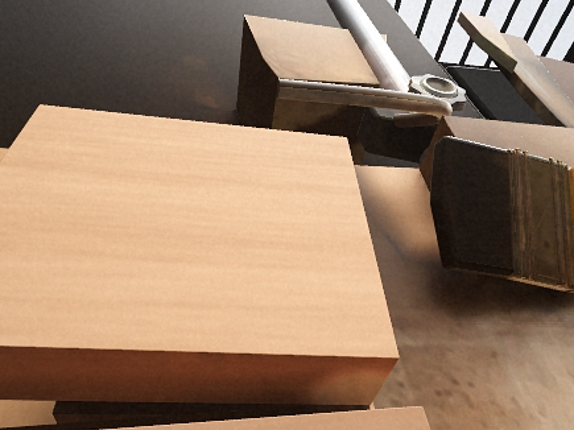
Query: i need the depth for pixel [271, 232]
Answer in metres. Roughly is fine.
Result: roughly 0.09 meters
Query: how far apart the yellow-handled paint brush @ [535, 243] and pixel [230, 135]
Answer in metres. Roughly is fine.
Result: roughly 0.16 meters
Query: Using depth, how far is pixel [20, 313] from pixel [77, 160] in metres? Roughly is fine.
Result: roughly 0.04 meters
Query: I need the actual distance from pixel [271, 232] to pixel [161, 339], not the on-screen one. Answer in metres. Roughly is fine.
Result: roughly 0.03 meters
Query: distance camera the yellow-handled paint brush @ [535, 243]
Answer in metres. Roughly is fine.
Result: roughly 0.21 meters
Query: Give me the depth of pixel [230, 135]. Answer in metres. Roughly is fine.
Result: roughly 0.12 meters
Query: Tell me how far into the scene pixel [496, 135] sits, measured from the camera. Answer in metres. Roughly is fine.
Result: roughly 0.25 meters
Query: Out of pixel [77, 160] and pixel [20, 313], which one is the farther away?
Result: pixel [77, 160]
